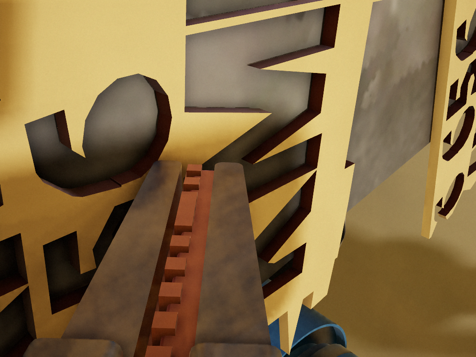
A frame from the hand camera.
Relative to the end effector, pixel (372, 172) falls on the right.
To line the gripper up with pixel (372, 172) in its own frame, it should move 1.6 inches to the right and 0.8 inches down.
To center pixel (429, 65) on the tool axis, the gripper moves 2.2 inches to the right and 0.2 inches up.
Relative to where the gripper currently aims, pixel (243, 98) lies 0.3 inches to the right and 0.5 inches up.
